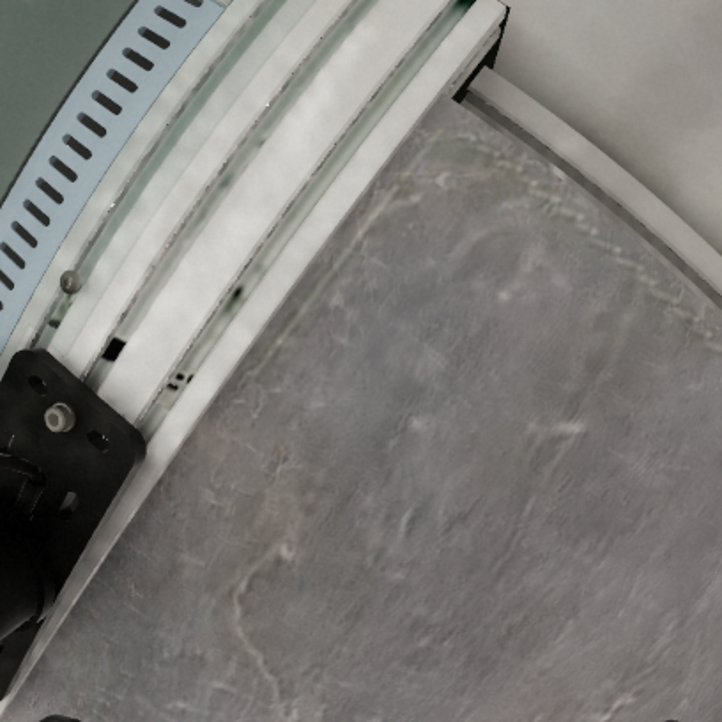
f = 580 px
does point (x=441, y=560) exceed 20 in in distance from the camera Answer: no
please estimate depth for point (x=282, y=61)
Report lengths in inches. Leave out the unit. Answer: 7.6
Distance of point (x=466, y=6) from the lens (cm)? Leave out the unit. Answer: 19.0
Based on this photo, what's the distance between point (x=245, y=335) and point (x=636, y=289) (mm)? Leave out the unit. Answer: 143
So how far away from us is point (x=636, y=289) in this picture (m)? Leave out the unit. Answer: 0.195
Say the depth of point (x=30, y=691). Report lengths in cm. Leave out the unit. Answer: 24.6
